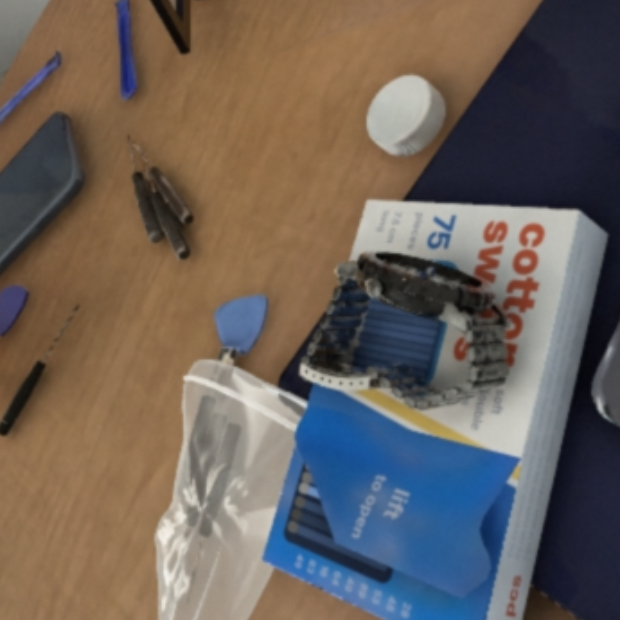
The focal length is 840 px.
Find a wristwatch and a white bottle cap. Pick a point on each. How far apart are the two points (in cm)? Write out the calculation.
Wristwatch: at (453, 297), depth ≈ 23.4 cm
White bottle cap: at (398, 115), depth ≈ 32.9 cm
Difference in the image plane ≈ 7.3 cm
Depth difference = 32.9 - 23.4 = 9.5 cm
Distance = √(difference in the image plane² + depth difference²) = √(7.3² + 9.5²) = 12.0 cm
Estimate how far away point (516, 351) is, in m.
0.248
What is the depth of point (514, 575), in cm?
23.8
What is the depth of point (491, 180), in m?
0.294
